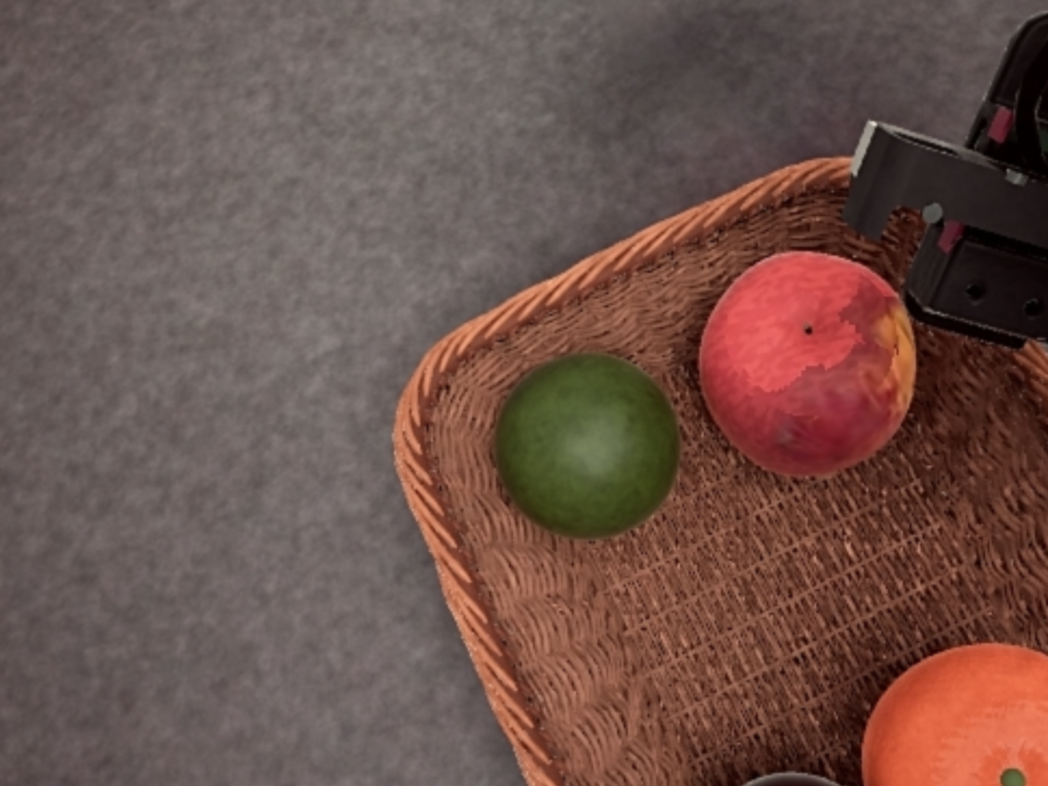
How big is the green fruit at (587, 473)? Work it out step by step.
Actual size ≈ 6.5 cm
Edge pixels: (587, 351), (587, 541)
Size in pixels = 541 - 351 = 190 px
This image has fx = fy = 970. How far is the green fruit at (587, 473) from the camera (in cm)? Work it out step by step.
Depth = focal length · actual size / size in pixels = 970 · 6.5 / 190 = 33.2 cm
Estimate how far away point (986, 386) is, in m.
0.324
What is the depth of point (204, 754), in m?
0.369
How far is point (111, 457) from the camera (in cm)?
40.6
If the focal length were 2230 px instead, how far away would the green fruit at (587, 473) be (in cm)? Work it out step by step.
Depth = focal length · actual size / size in pixels = 2230 · 6.5 / 190 = 76.3 cm
